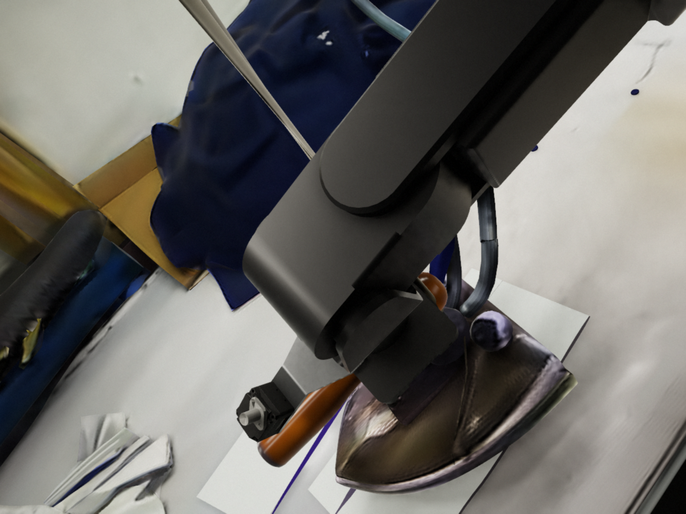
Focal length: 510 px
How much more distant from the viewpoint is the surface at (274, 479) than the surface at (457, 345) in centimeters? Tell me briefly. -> 13.6 cm behind.
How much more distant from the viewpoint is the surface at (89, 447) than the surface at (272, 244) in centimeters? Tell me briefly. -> 44.1 cm behind.
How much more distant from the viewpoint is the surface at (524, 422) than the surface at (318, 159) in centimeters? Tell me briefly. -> 16.6 cm behind.
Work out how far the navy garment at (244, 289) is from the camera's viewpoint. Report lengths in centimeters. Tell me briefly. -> About 76.5 cm.
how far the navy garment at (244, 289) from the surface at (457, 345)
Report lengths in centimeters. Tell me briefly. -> Somewhere around 42.7 cm.
